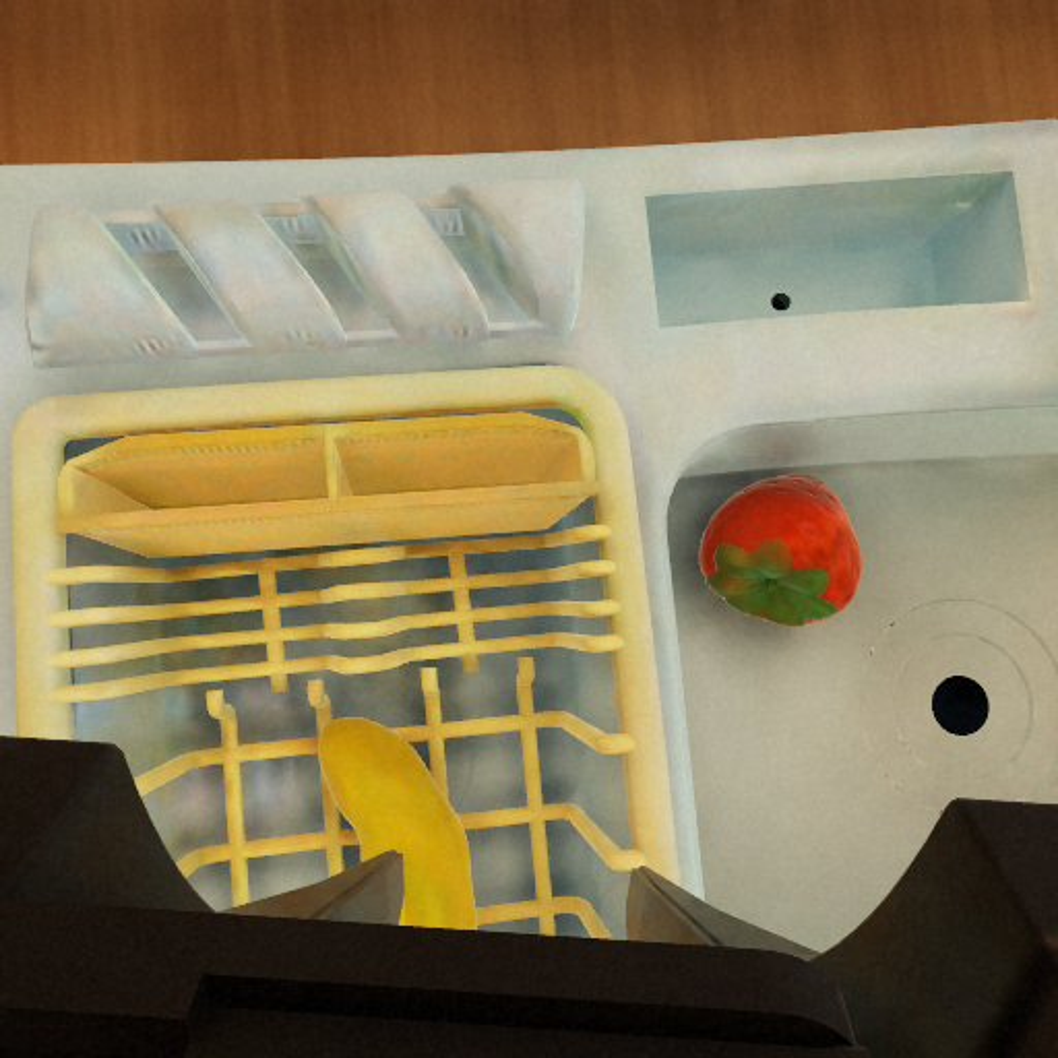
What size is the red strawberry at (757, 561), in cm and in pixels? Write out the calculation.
Physical size ≈ 4.0 cm
Opposite edges: (705, 579), (853, 530)
Size in the image = √((853 - 705)² + (579 - 530)²) = 156 px
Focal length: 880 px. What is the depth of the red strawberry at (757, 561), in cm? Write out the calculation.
Depth = focal length · physical size / size in the image = 880 · 4.0 / 156 = 22.6 cm
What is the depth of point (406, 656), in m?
0.211
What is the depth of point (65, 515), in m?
0.180
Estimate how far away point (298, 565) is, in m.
0.221
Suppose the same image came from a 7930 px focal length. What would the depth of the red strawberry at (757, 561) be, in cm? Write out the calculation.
Depth = focal length · physical size / size in the image = 7930 · 4.0 / 156 = 203.3 cm
